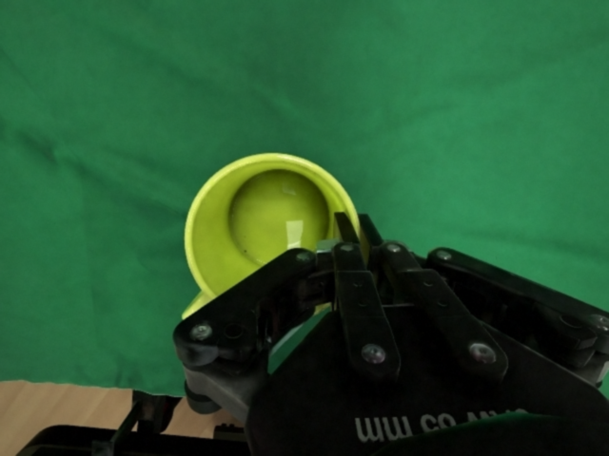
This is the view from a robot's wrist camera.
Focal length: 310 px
**Question:** From where the camera stands, is the spot at pixel (602, 313) or the spot at pixel (185, 25) closer?
**Answer:** spot at pixel (602, 313)

**Question:** the depth at the spot at pixel (91, 431) (cm)? Leave out the unit.
**Answer:** 30.5

**Question:** Depth of the spot at pixel (341, 194) from the viewer (cm)? Leave out the unit.
**Answer:** 14.9

**Question:** How far from the camera would you say the spot at pixel (37, 273) is (cm)? Leave out the unit.
**Answer:** 27.5

**Question:** What depth does the camera see the spot at pixel (290, 149) at (cm)? Leave out the unit.
**Answer:** 26.5

**Question:** I want to know how far the spot at pixel (185, 25) is from the spot at pixel (290, 149). In cm, please. Leave out the unit.
**Answer:** 12.5

**Question:** does the camera sit more than 10 cm from the spot at pixel (8, 258)
Reply YES or NO.
**Answer:** YES.

**Question:** Tell me the distance between the spot at pixel (8, 258) and the spot at pixel (37, 273). In cm, please. Leave out the unit.
**Answer:** 2.7

